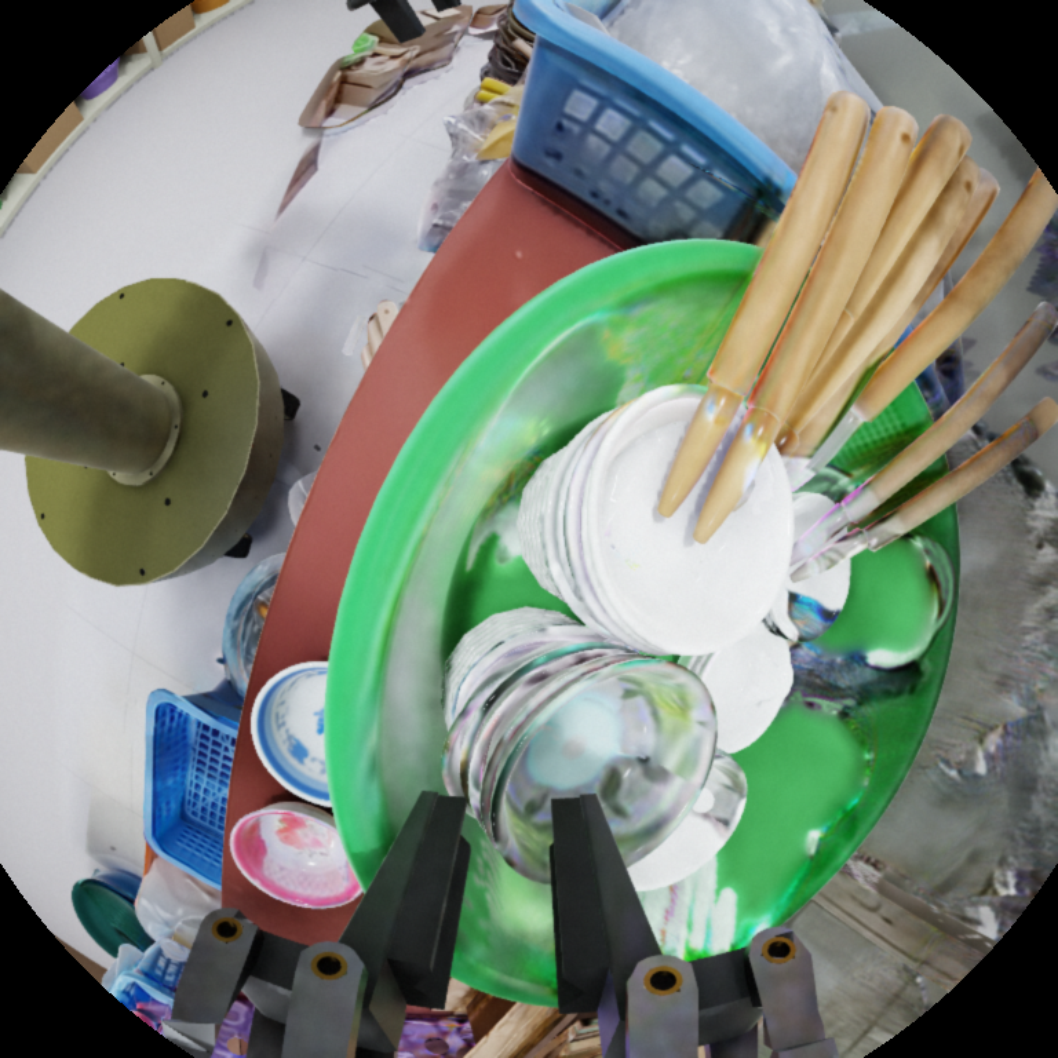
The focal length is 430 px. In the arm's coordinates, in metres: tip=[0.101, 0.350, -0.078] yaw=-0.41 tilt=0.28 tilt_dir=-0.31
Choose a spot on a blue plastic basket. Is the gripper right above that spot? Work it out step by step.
Blue plastic basket: at (620, 109)
Spot straight below the gripper: (503, 816)
Gap right in the image ~ 0.066 m
Gap up in the image ~ 0.302 m
Image right, in the arm's axes = (cos(yaw), sin(yaw)) = (cos(-0.41), sin(-0.41)) = (0.917, -0.399)
Image up, in the arm's axes = (-sin(yaw), cos(yaw)) = (0.399, 0.917)
Move = gap right * image right + gap up * image up = 0.066 * (0.917, -0.399) + 0.302 * (0.399, 0.917) = (0.181, 0.251) m
Goal = tip + move = (0.101, 0.350) + (0.181, 0.251) = (0.282, 0.601) m
Length of the move = sqrt(0.181**2 + 0.251**2) = 0.309 m
Lined up (within 0.02 m)? 0.309 >= 0.02, so no
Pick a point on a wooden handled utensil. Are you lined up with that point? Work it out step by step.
Wooden handled utensil: at (770, 398)
Spot straight below the gripper: (503, 816)
Gap right in the image ~ 0.092 m
Gap up in the image ~ 0.125 m
Image right, in the arm's axes = (cos(yaw), sin(yaw)) = (cos(-0.41), sin(-0.41)) = (0.917, -0.399)
Image up, in the arm's axes = (-sin(yaw), cos(yaw)) = (0.399, 0.917)
Move = gap right * image right + gap up * image up = 0.092 * (0.917, -0.399) + 0.125 * (0.399, 0.917) = (0.134, 0.078) m
Goal = tip + move = (0.101, 0.350) + (0.134, 0.078) = (0.235, 0.428) m
Length of the move = sqrt(0.134**2 + 0.078**2) = 0.155 m
Lined up (within 0.02 m)? 0.155 >= 0.02, so no
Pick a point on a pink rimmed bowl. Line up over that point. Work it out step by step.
Pink rimmed bowl: at (301, 869)
Spot straight below the gripper: (503, 816)
Gap right in the image ~ -0.112 m
Gap up in the image ~ -0.144 m
Image right, in the arm's axes = (cos(yaw), sin(yaw)) = (cos(-0.41), sin(-0.41)) = (0.917, -0.399)
Image up, in the arm's axes = (-sin(yaw), cos(yaw)) = (0.399, 0.917)
Move = gap right * image right + gap up * image up = -0.112 * (0.917, -0.399) + (-0.144) * (0.399, 0.917) = (-0.160, -0.087) m
Goal = tip + move = (0.101, 0.350) + (-0.160, -0.087) = (-0.059, 0.263) m
Length of the move = sqrt((-0.160)**2 + (-0.087)**2) = 0.182 m
Lined up to begin with (within 0.02 m)? 0.182 >= 0.02, so no
